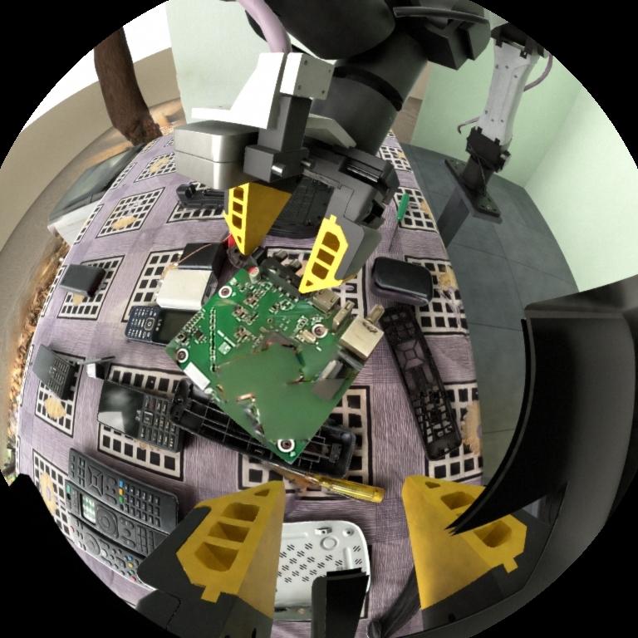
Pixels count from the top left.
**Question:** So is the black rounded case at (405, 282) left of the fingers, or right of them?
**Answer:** Right

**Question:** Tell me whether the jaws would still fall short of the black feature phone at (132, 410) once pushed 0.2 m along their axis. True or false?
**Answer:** False

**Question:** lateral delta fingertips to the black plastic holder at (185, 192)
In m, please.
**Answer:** Left: 0.235 m

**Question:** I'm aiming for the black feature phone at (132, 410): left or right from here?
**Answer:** Left

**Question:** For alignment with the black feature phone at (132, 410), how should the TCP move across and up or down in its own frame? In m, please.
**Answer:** Left: 0.221 m, down: 0.059 m

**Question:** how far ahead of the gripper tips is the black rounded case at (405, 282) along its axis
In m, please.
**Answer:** Around 0.215 m

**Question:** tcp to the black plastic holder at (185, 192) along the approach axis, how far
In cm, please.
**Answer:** Around 30.2 cm

